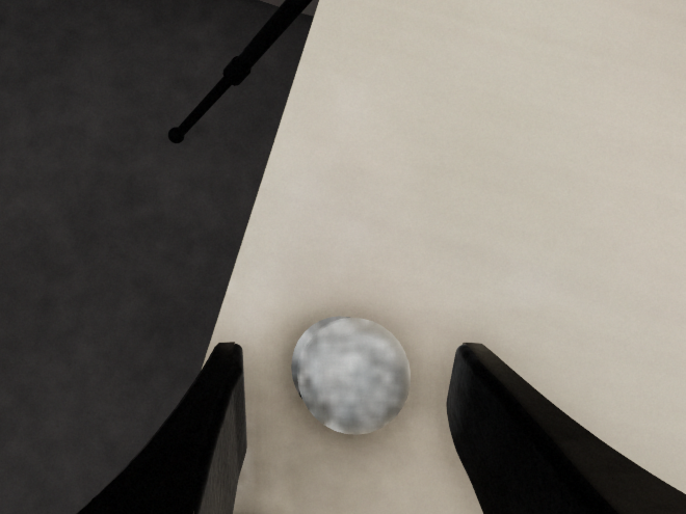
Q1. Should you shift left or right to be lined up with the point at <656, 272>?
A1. right

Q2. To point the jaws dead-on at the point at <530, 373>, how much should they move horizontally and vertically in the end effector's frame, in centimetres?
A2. 5.5 to the right and 1.5 down

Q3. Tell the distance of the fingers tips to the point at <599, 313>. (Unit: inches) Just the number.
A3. 3.2

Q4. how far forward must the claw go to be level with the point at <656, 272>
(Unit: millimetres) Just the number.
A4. 35

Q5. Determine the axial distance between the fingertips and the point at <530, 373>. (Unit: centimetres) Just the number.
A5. 1.8

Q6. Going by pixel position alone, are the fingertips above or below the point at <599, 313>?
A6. below

